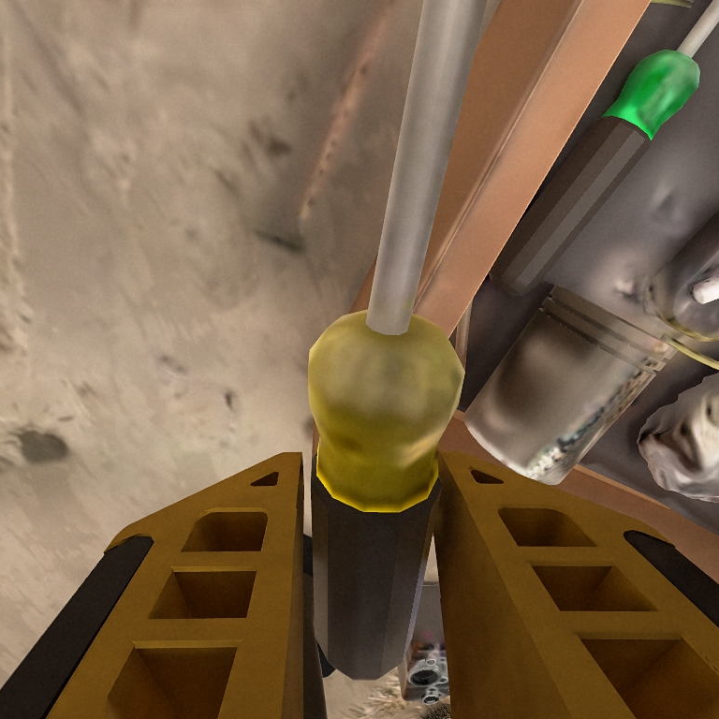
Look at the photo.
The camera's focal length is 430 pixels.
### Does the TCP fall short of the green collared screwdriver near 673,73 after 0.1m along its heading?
yes

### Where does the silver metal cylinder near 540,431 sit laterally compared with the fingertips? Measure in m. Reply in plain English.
0.085m to the right, roughly.

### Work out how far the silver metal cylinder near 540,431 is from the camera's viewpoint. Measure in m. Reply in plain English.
Its depth is about 0.190m.

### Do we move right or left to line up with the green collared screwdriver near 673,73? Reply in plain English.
Right, that's it.

